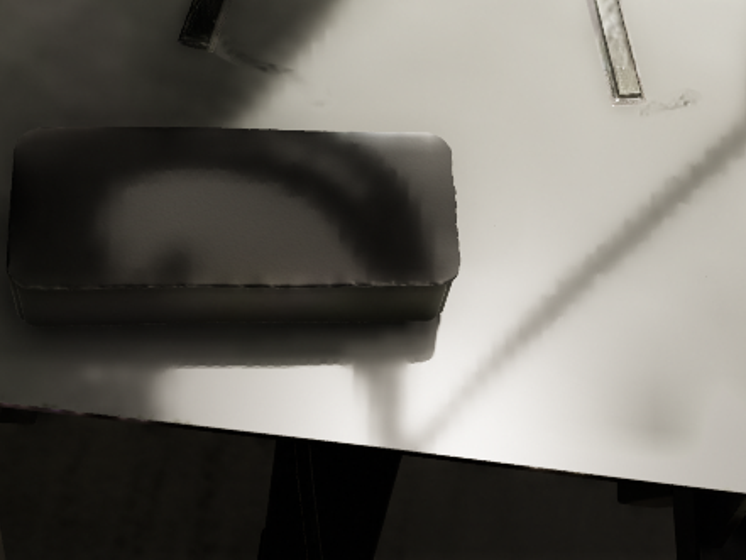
The true length of the grey rectangular block, not its pixel size, is 0.128 m.
The grey rectangular block is roughly 0.057 m across.
The range from the camera to the grey rectangular block is 0.465 m.
Along the camera's viewing axis, the small white board at (619,313) is 0.499 m out.
